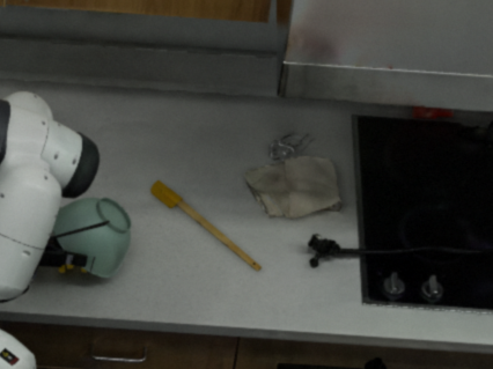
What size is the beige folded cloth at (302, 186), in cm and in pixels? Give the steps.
True size ≈ 17.2 cm
Opposite edges: (252, 195), (337, 180)
Size in pixels = √((337 − 252)² + (195 − 180)²) = 86 px
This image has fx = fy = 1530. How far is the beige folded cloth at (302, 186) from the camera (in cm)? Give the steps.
Distance from the camera = focal length × true size ÷ size in pixels = 1530 × 17.2 ÷ 86 = 306.0 cm
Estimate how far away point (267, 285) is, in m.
2.895
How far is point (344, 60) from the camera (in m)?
2.349
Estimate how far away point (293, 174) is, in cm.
304.7
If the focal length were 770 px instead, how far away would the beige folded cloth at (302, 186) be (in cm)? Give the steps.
Distance from the camera = focal length × true size ÷ size in pixels = 770 × 17.2 ÷ 86 = 154.0 cm
